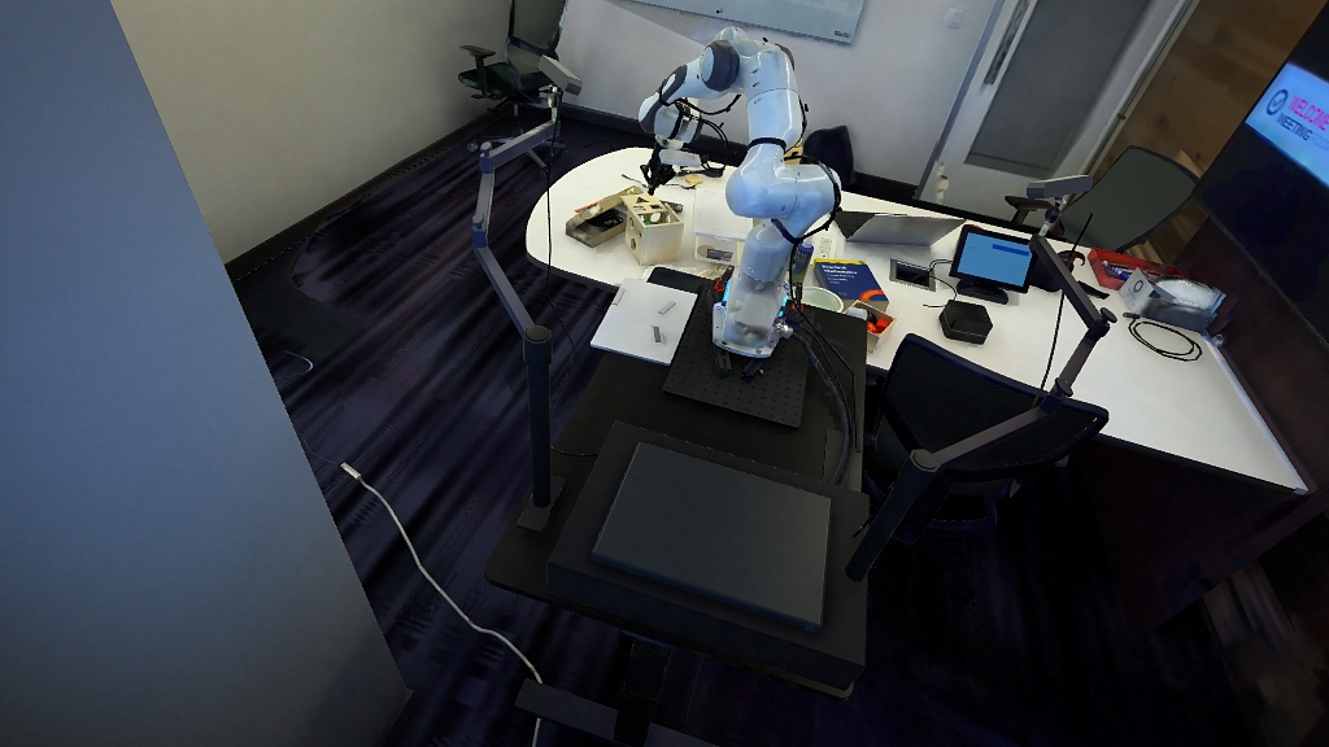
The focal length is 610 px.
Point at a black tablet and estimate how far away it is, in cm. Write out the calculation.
Position in the image: (1005, 258)
Opposite edges: (954, 258), (1032, 275)
Span in the image = √((1032 − 954)² + (275 − 258)²) = 80 px
Actual span ≈ 26.1 cm
Distance = focal length × actual span ÷ span in the image = 610 × 26.1 ÷ 80 = 199.0 cm
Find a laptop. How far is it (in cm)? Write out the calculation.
Position in the image: (688, 536)
Opposite edges: (615, 498), (826, 566)
Span in the image = √((826 − 615)² + (566 − 498)²) = 222 px
Actual span ≈ 34.7 cm
Distance = focal length × actual span ÷ span in the image = 610 × 34.7 ÷ 222 = 95.3 cm
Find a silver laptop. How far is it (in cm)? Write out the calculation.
Position in the image: (903, 230)
Opposite edges: (837, 225), (949, 232)
Span in the image = √((949 − 837)² + (232 − 225)²) = 112 px
Actual span ≈ 39.7 cm
Distance = focal length × actual span ÷ span in the image = 610 × 39.7 ÷ 112 = 216.2 cm
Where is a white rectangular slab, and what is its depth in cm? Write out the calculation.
Position in the image: (654, 324)
Opposite edges: (607, 311), (683, 330)
Span in the image = √((683 − 607)² + (330 − 311)²) = 78 px
Actual span ≈ 19.8 cm
Distance = focal length × actual span ÷ span in the image = 610 × 19.8 ÷ 78 = 154.8 cm
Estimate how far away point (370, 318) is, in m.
2.78
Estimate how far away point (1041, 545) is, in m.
2.27
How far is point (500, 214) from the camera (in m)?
3.62
